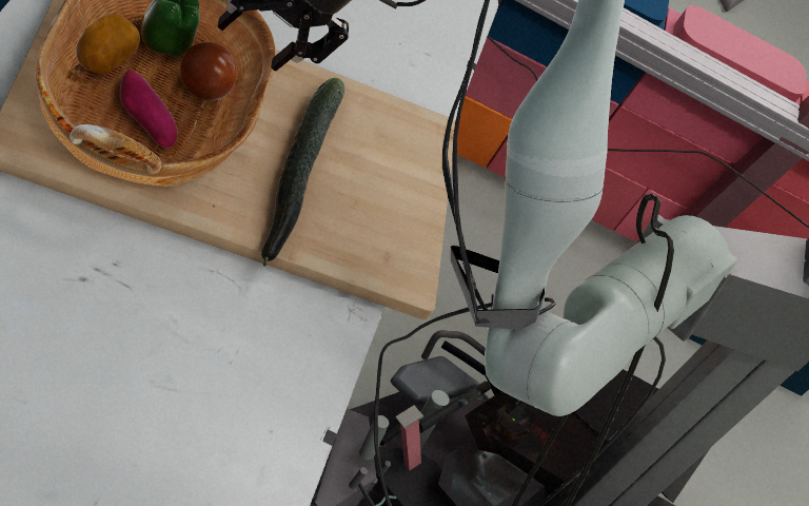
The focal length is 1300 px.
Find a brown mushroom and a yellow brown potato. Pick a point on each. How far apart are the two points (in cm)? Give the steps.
Brown mushroom: pixel (217, 64), depth ≈ 161.5 cm
Yellow brown potato: pixel (99, 38), depth ≈ 157.7 cm
Gap across the image ≈ 14.0 cm
Depth gap = 161.5 - 157.7 = 3.8 cm
Total distance = √(gap across the image² + depth gap²) = √(14.0² + 3.8²) = 14.5 cm
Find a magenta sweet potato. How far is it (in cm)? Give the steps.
Position in the image: (134, 98)
Edges: (122, 78), (174, 143)
Span in pixels = √((174 - 122)² + (143 - 78)²) = 83 px
Real span ≈ 10.7 cm
Depth = focal length × real span / span in pixels = 1300 × 10.7 / 83 = 167.6 cm
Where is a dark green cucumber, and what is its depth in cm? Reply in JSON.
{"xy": [330, 102], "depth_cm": 170.7}
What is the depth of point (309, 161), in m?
1.630
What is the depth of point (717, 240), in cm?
144.1
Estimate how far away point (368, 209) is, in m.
1.666
